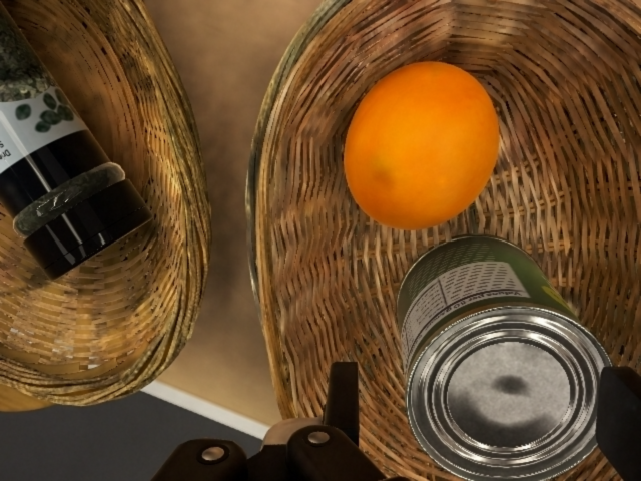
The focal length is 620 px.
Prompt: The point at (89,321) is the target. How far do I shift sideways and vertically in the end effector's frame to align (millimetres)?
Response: left 148 millimetres / down 19 millimetres

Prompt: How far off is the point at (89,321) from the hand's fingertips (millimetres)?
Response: approx. 181 millimetres

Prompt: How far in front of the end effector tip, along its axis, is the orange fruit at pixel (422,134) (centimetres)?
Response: approx. 4.7 centimetres

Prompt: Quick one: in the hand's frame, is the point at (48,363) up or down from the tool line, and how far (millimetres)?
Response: down 31 millimetres

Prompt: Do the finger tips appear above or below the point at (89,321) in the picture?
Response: below

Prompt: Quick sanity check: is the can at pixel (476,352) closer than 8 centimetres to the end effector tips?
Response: yes

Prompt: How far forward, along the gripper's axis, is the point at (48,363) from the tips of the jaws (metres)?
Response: approx. 0.084 metres

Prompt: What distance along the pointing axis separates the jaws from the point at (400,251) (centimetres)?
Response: approx. 10.5 centimetres

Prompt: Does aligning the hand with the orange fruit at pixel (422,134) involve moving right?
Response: no

